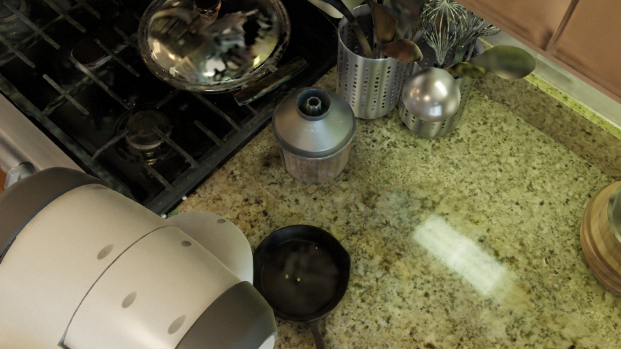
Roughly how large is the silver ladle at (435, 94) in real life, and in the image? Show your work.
True span ≈ 8.6 cm
Edges: (402, 94), (460, 94)
Span in pixels = 460 - 402 = 58 px
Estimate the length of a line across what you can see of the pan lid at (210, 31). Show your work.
True span ≈ 27.1 cm
Edges: (138, 31), (289, 31)
Span in pixels = 289 - 138 = 151 px
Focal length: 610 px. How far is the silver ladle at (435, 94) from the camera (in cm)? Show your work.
Distance = focal length × true span / span in pixels = 610 × 8.6 / 58 = 90.4 cm
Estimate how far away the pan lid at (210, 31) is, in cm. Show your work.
Distance = focal length × true span / span in pixels = 610 × 27.1 / 151 = 109.5 cm
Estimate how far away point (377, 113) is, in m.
1.118
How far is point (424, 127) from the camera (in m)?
1.093
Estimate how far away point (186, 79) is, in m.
1.045
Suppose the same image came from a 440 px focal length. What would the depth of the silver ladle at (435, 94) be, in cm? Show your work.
Distance = focal length × true span / span in pixels = 440 × 8.6 / 58 = 65.2 cm
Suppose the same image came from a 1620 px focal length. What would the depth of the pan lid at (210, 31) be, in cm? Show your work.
Distance = focal length × true span / span in pixels = 1620 × 27.1 / 151 = 290.7 cm
